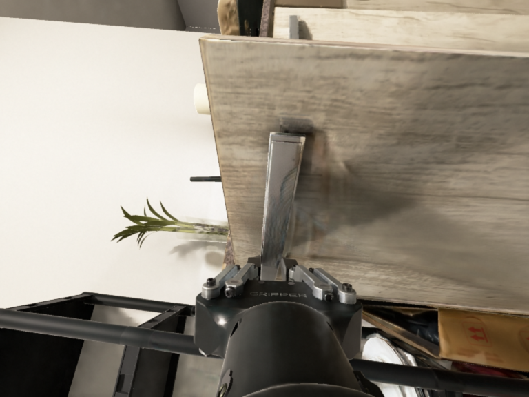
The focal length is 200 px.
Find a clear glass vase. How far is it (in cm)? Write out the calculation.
Location: (191, 227)
Edge pixels: (201, 240), (203, 217)
Size in the image = √((203 − 201)² + (240 − 217)²) = 23 px
Physical size ≈ 7.2 cm
Distance from the camera = focal length × physical size / size in the image = 200 × 7.2 / 23 = 62.6 cm
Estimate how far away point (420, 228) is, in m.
0.195
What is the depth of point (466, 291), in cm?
29.0
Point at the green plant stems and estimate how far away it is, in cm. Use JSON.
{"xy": [159, 225], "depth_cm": 61.9}
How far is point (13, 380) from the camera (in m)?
0.498
